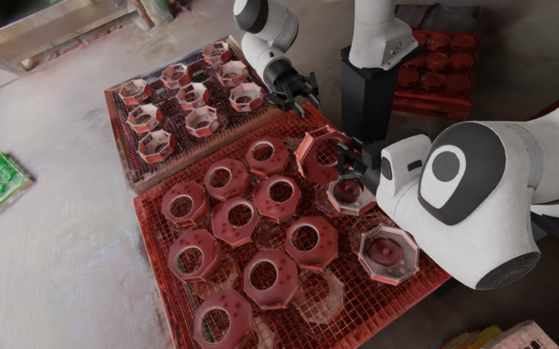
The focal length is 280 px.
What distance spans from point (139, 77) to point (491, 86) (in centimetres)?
207.5

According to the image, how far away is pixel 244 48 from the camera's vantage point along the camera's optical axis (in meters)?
0.790

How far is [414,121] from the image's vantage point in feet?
5.820

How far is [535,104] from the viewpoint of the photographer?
1.669 m

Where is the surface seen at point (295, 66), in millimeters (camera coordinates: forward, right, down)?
(2315, 129, -898)

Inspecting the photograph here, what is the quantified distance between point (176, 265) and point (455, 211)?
577 millimetres

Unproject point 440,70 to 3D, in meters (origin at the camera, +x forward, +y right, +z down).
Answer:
(1.629, 0.941, -0.606)

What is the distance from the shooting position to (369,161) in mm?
398

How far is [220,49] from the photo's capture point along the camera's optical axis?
1.254 m

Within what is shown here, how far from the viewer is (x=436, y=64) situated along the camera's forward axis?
5.295ft

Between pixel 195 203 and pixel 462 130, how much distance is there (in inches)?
23.97

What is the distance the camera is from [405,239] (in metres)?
0.615

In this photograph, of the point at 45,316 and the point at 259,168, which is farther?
the point at 45,316

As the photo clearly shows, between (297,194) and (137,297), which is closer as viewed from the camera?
(297,194)

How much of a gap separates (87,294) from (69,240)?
0.435 metres

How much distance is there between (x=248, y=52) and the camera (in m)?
0.772

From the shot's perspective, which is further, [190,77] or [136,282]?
[136,282]
